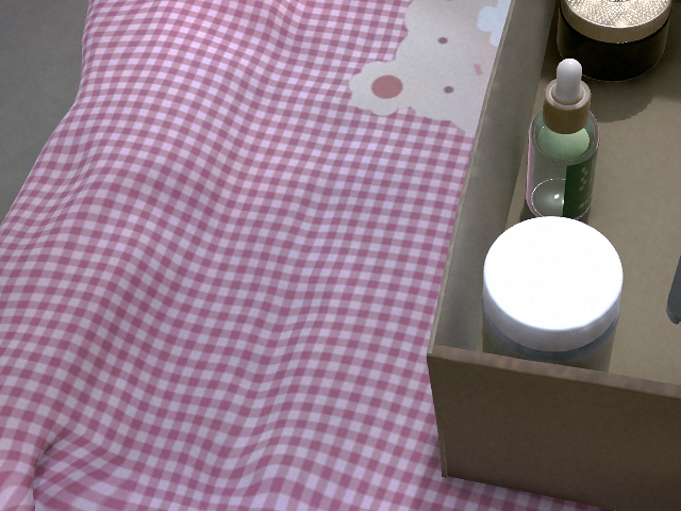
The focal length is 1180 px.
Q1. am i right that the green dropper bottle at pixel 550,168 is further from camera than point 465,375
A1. Yep

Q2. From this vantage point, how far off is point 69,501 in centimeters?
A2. 49.3

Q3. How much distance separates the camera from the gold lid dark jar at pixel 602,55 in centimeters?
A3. 58.1

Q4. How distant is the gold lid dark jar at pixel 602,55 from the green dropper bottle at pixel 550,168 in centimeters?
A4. 9.4

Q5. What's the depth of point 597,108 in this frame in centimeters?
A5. 58.8

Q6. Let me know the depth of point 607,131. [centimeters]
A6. 58.0

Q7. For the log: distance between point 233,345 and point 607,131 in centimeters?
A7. 21.1

